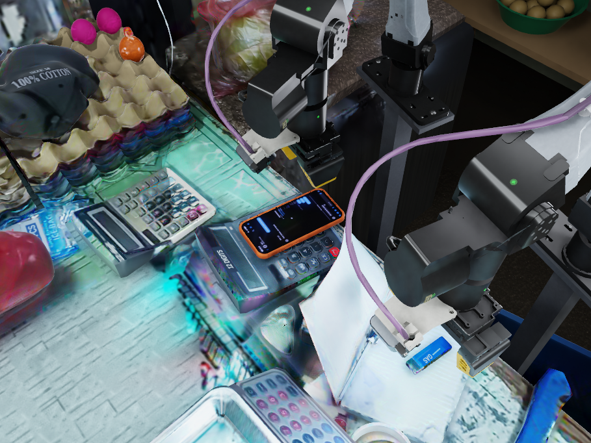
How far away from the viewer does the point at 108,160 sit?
3.182 ft

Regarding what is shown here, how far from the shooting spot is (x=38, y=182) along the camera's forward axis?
910mm

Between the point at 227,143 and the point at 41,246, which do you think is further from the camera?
the point at 227,143

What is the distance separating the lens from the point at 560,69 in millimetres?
1895

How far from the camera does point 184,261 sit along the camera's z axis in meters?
0.89

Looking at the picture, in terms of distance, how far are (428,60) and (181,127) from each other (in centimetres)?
45.0

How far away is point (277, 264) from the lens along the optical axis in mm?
866

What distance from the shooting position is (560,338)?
133.7 centimetres

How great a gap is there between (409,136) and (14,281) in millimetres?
780

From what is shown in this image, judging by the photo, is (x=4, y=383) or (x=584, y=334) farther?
(x=584, y=334)

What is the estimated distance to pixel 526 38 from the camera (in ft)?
6.50

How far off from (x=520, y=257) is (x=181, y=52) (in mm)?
1203

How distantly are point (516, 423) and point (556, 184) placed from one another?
1.273 feet

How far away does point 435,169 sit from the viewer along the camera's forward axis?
1.77 m

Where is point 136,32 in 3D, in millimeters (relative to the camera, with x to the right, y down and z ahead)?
(-381, -455, 1391)

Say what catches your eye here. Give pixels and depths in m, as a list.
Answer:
- silver calculator [168,199]: 0.951 m
- smartphone [265,244]: 0.872 m
- blue lighter [441,342]: 0.770 m
- knife [550,403]: 0.723 m
- grey cap [36,97]: 0.898 m
- orange egg [131,46]: 1.018 m

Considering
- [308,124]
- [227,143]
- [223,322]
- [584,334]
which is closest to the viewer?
[308,124]

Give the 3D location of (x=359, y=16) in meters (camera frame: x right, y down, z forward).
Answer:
(0.154, -0.495, 1.389)
